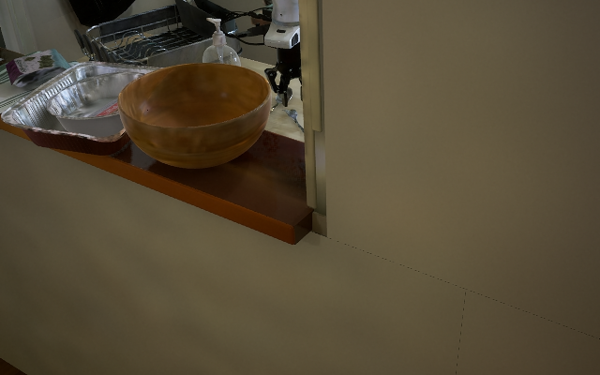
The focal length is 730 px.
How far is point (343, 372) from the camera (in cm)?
140.1
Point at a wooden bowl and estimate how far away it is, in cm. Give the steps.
Position in the image: (205, 133)
Opposite edges: (120, 115), (269, 115)
Apparent span = 269 - 120 = 149 px
Real span ≈ 26.1 cm
Distance from the camera = focal length · real span / apparent span = 730 · 26.1 / 149 = 127.9 cm
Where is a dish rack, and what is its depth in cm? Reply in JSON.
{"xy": [168, 16], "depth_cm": 224.5}
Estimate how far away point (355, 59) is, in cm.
102.8
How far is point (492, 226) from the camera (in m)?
1.034
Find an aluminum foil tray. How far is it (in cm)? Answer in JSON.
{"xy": [34, 110], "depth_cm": 147.5}
